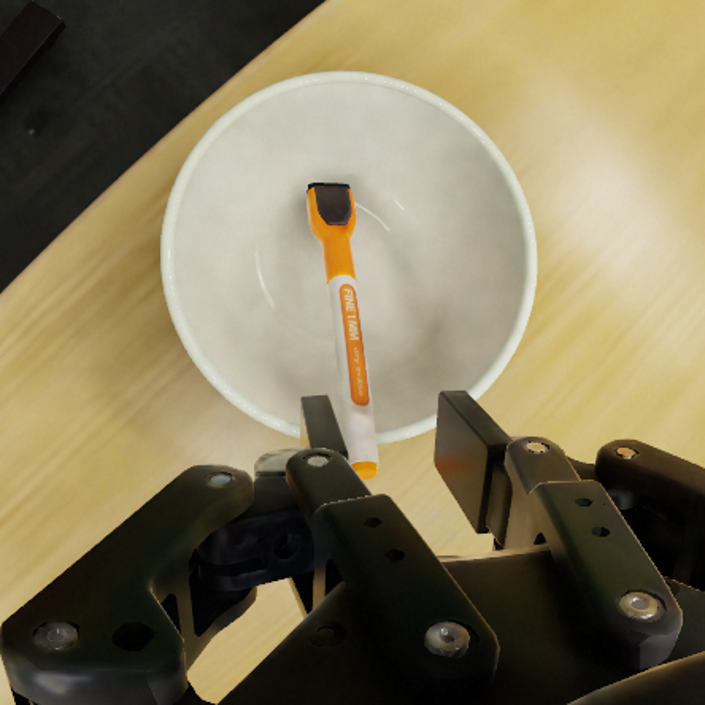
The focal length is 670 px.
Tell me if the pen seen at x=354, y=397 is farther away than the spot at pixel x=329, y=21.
no
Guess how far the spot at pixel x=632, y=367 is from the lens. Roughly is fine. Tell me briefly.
30 cm, roughly.
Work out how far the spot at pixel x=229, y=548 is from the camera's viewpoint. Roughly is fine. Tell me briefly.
Estimated at 11 cm.
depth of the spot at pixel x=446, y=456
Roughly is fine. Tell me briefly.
17 cm from the camera.
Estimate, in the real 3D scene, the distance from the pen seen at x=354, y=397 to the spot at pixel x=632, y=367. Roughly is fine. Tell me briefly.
Straight line: 16 cm.
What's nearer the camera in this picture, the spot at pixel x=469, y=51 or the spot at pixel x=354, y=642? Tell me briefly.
I'd say the spot at pixel x=354, y=642.
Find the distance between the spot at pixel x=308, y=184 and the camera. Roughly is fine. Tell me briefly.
That's 26 cm.
